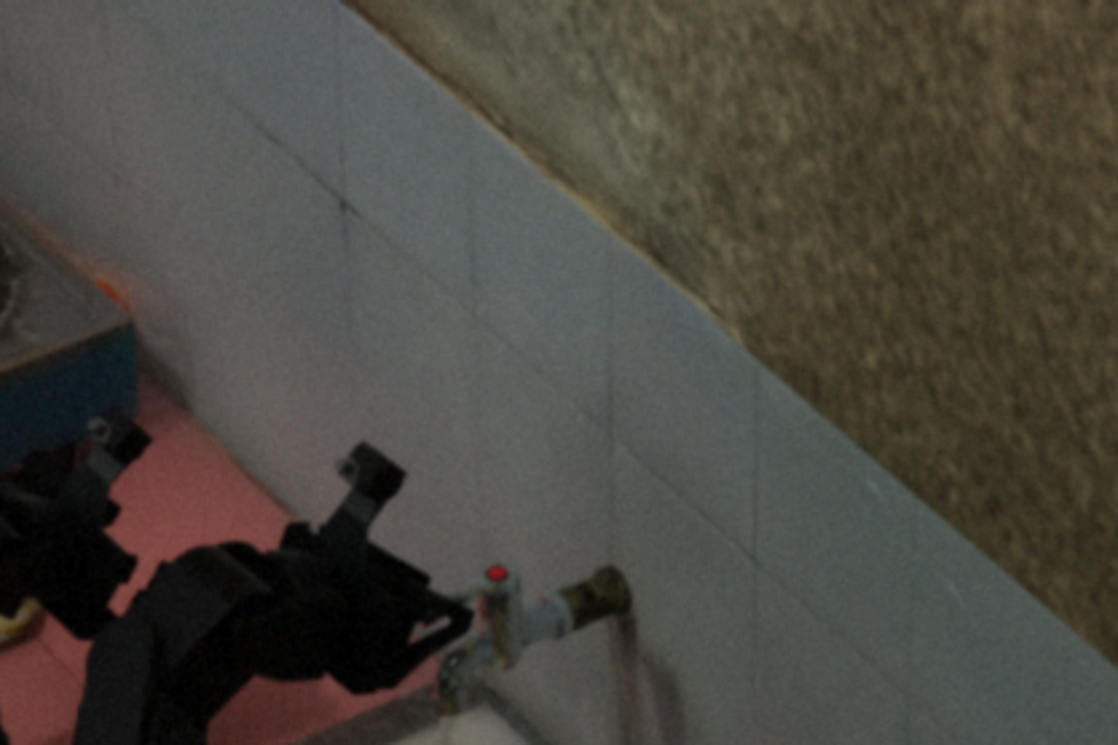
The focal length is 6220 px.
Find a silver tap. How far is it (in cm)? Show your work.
Location: (465, 660)
Endpoints: (434, 683), (621, 571)
Size in pixels = √((621 - 434)² + (683 - 571)²) = 218 px
Real size ≈ 13.8 cm
Distance from the camera = focal length · real size / size in pixels = 6220 · 13.8 / 218 = 393.7 cm
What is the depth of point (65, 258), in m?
4.23
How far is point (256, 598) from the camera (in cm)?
357.6
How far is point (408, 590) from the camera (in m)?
3.65
